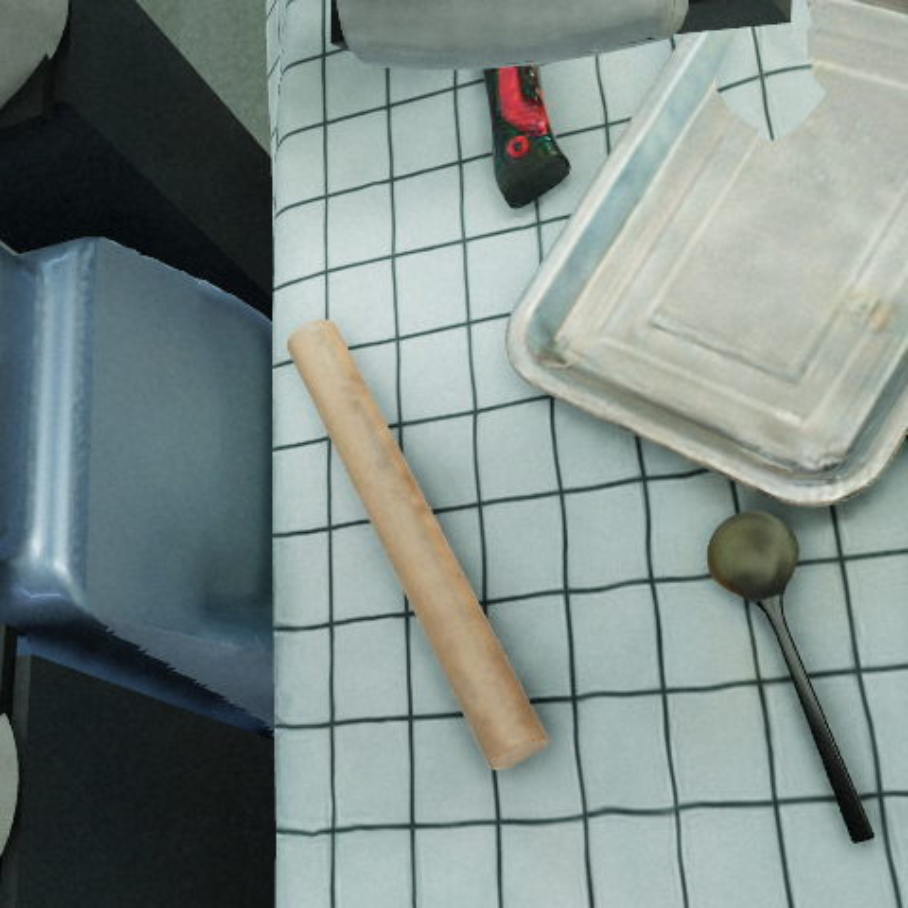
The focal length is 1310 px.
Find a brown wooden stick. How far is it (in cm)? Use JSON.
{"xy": [504, 702], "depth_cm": 54.6}
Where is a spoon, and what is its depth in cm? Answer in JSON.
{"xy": [750, 557], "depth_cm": 52.9}
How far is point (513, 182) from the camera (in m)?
0.631
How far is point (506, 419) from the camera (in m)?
0.615
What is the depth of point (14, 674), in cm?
69.4
